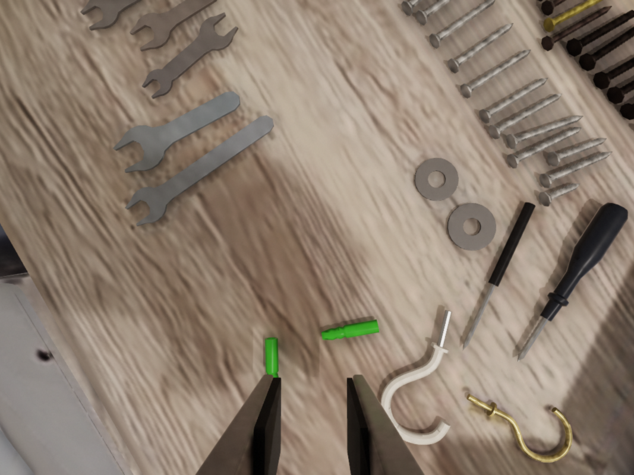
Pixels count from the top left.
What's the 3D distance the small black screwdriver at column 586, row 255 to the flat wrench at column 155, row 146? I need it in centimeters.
21.8 centimeters

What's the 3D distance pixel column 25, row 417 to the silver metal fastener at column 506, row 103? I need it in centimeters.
27.8 centimeters

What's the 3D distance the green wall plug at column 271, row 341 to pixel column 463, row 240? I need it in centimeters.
10.8 centimeters

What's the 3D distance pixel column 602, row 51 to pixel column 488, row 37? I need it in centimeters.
5.5 centimeters

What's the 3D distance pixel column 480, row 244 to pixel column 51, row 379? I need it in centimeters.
22.1 centimeters

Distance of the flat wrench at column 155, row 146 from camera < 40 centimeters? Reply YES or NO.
YES

